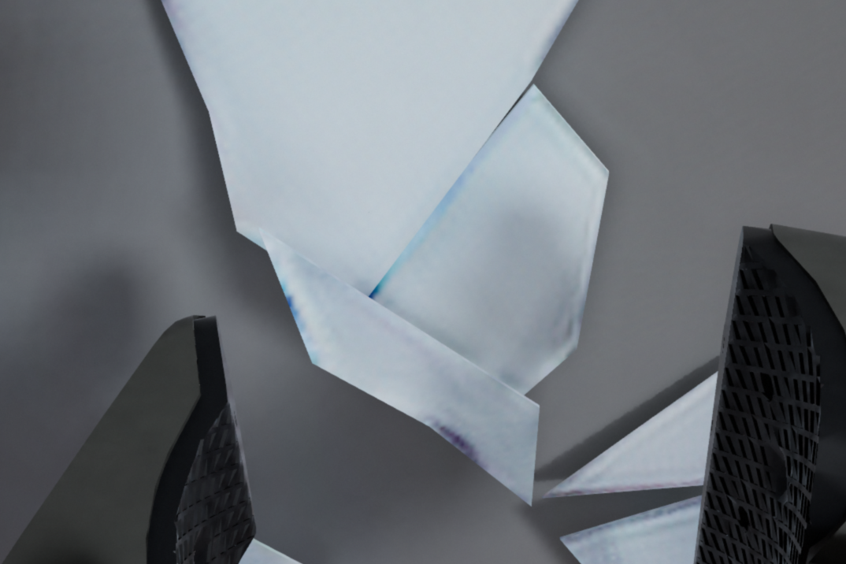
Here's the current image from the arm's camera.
can u tell if the point at (569,325) is left or right of gripper
right
Does the TCP fall short of the point at (528,370) after 1.4 inches along its heading?
no
